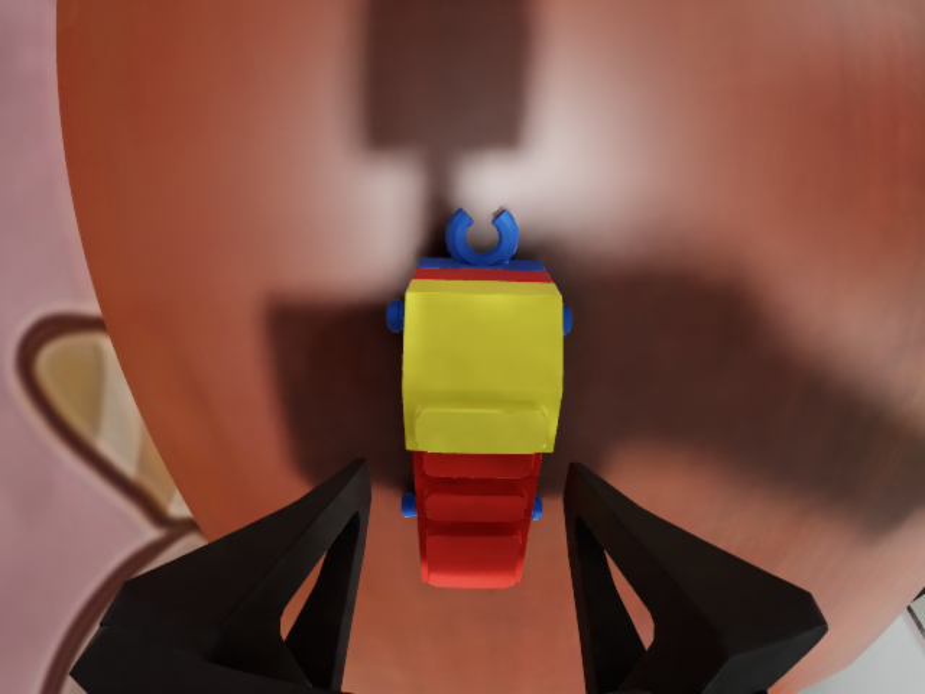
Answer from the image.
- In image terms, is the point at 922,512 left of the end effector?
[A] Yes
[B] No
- B
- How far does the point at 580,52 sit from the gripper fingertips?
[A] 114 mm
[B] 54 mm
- A
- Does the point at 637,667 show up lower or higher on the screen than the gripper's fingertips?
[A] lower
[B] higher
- A
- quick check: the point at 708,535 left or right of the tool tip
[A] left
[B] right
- B
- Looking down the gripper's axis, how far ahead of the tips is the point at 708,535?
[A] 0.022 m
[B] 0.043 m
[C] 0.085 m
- A
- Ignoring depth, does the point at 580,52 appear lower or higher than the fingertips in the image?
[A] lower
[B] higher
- B
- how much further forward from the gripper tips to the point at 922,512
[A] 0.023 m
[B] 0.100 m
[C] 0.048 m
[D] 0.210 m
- A
